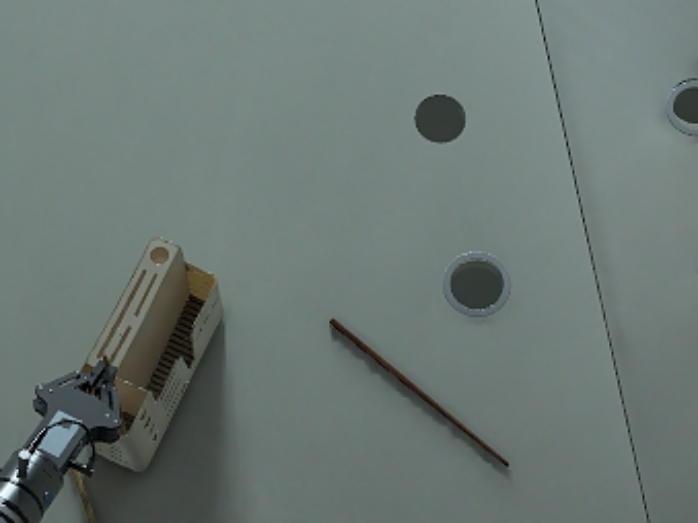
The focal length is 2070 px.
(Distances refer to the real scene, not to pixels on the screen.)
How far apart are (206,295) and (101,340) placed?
18.5 cm

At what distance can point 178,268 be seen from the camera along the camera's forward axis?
215.8 centimetres

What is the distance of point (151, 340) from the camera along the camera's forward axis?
7.154ft

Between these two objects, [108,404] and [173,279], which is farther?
[173,279]

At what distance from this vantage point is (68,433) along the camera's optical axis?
1.928 m

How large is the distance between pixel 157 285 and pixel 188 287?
13.3 centimetres

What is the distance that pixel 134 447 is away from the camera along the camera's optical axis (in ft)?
6.955

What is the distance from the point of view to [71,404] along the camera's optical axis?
1.954 metres

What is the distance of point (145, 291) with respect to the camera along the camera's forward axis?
2.112 m

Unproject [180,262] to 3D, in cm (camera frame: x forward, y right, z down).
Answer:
(215.4, -17.6, 0.1)

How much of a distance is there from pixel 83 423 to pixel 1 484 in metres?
0.118

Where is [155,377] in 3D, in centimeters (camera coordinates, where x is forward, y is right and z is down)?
(224.2, -21.0, 12.6)

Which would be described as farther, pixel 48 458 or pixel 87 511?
pixel 87 511

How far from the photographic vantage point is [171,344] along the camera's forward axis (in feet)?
7.390

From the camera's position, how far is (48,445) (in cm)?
191.3

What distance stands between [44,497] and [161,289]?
0.327 meters
